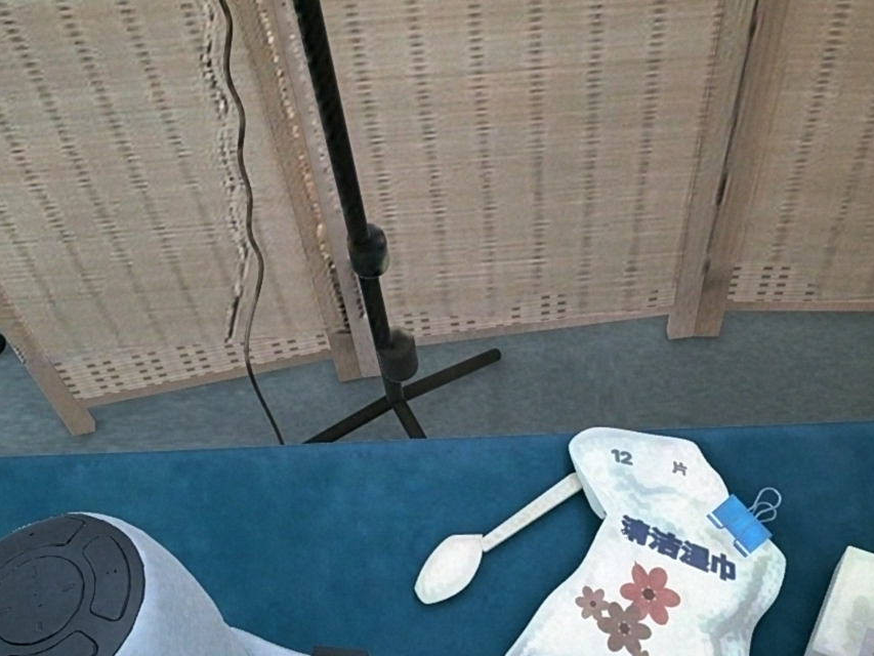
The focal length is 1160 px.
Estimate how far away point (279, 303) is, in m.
1.516
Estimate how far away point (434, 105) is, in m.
1.237
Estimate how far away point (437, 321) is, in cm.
158.7
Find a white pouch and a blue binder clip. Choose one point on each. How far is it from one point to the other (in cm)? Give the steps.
White pouch: pixel (647, 593), depth ≈ 67.6 cm
Blue binder clip: pixel (748, 536), depth ≈ 68.9 cm
Offset across the image ≈ 7.0 cm
Depth offset = 68.9 − 67.6 = 1.3 cm
Straight-line distance = √(offset across the image² + depth offset²) = √(7.0² + 1.3²) = 7.1 cm
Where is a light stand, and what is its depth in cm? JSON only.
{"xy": [396, 341], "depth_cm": 136.1}
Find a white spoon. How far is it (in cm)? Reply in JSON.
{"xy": [462, 559], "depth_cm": 73.1}
